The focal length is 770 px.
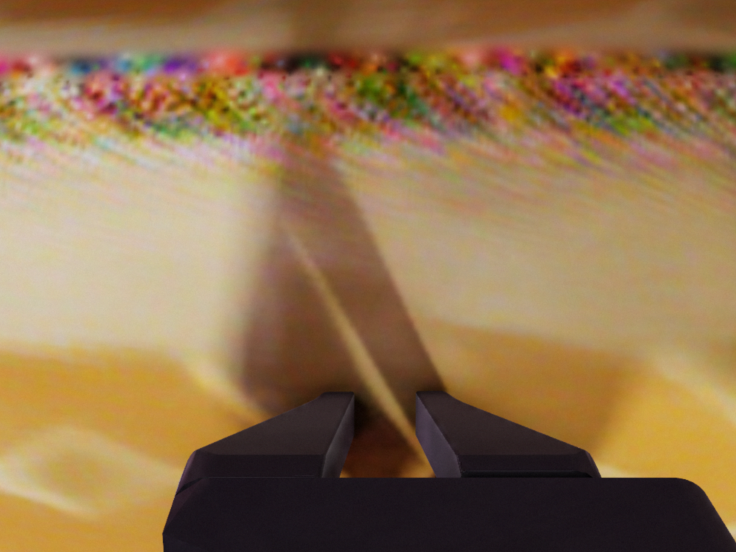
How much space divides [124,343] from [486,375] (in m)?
0.07

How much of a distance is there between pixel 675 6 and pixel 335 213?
89mm

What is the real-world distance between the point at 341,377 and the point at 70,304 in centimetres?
5.5

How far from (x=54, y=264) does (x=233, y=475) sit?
70mm

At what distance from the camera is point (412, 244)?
0.499 feet

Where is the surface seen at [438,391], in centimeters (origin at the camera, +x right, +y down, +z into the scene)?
(1.4, 2.3, 15.6)

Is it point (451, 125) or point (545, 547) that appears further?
point (451, 125)

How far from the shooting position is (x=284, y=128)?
6.05 inches

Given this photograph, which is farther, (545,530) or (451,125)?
(451,125)

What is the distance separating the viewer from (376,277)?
0.15 metres

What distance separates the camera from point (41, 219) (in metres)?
0.15

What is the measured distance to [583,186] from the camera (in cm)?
15.5

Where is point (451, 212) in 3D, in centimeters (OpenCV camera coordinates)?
(1.7, -1.3, 15.3)

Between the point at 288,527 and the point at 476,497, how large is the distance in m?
0.02

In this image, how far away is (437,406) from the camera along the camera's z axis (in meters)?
0.14

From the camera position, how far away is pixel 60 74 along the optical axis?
0.512ft

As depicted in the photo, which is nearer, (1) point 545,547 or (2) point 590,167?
(1) point 545,547

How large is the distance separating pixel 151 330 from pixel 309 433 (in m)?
0.05

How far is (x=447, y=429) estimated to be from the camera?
0.396ft

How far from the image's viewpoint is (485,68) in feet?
0.52

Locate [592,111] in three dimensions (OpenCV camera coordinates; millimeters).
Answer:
(46, -34, 158)
